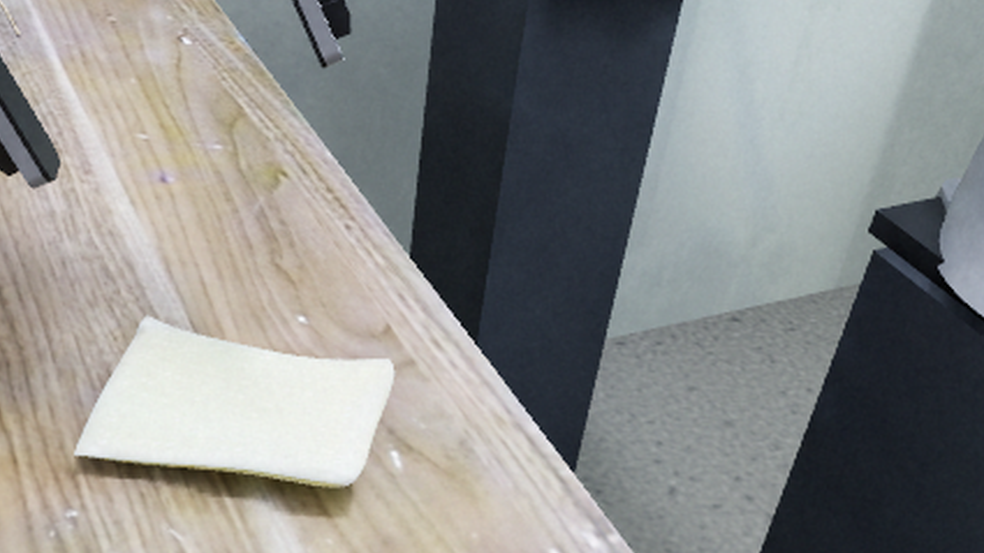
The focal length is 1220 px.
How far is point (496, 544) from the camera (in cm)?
42.7
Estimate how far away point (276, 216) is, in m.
0.58
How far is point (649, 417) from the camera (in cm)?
186.9
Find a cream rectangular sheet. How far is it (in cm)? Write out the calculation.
Position in the image: (181, 406)
Edges: (107, 384), (374, 433)
Size in the image = sqrt((374 - 107)^2 + (433 - 384)^2) = 271 px
Actual size: about 10.2 cm
Depth = focal length * actual size / size in the image = 1220 * 10.2 / 271 = 45.9 cm
